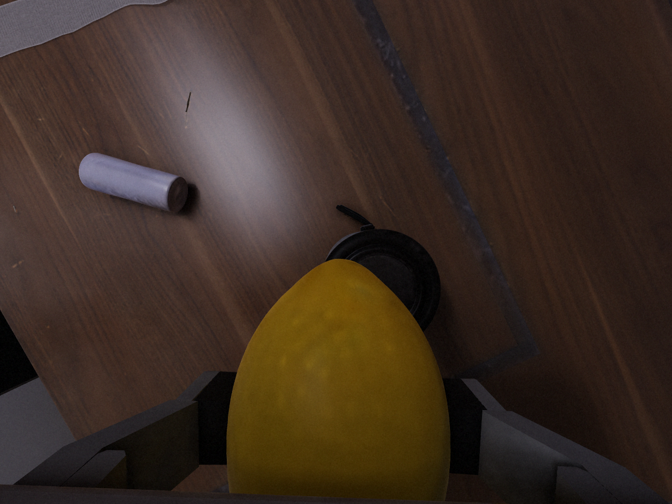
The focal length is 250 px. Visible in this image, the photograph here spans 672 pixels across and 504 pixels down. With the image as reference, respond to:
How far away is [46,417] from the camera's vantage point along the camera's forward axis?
33.75 inches

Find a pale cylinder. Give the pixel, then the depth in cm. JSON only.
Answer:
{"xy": [106, 170], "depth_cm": 22.7}

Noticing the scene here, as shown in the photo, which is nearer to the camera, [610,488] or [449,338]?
[610,488]

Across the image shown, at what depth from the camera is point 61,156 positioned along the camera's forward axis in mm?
256

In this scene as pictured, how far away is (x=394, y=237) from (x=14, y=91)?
0.40 m

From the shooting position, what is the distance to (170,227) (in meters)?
0.26

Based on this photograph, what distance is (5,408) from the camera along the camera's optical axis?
0.78 m

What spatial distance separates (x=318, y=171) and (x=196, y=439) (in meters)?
0.23

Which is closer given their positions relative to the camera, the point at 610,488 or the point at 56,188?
the point at 610,488

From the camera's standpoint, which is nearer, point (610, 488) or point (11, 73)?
point (610, 488)

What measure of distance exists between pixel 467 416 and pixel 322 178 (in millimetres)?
229

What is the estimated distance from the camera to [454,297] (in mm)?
263

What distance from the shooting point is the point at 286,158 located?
255mm

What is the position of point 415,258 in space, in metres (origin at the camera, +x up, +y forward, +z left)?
(-0.004, 0.163, -0.051)

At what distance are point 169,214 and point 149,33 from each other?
177 millimetres

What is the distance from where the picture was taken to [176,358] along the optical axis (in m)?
0.27

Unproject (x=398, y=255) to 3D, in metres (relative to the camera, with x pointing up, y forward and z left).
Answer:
(-0.002, 0.163, -0.040)

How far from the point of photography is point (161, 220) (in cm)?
25.9
